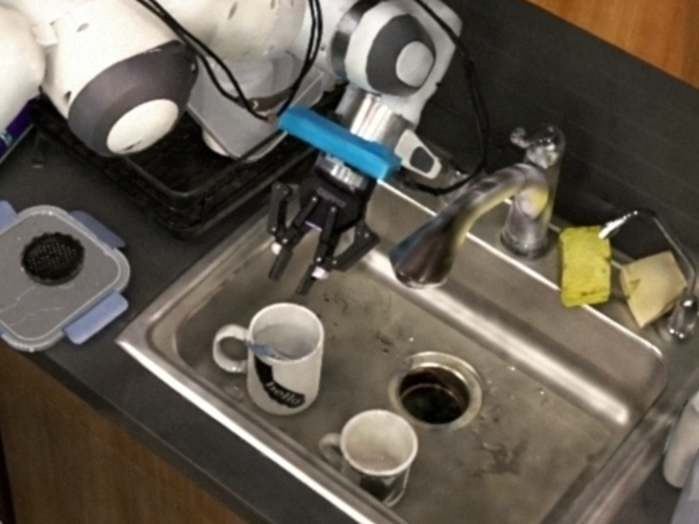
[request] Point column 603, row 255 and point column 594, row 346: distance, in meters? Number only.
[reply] 0.11
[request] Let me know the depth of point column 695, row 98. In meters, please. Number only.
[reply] 1.74
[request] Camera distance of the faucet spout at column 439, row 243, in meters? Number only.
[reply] 1.60
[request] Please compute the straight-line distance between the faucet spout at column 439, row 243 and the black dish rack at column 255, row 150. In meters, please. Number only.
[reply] 0.29
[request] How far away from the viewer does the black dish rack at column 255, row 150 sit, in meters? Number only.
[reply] 1.78
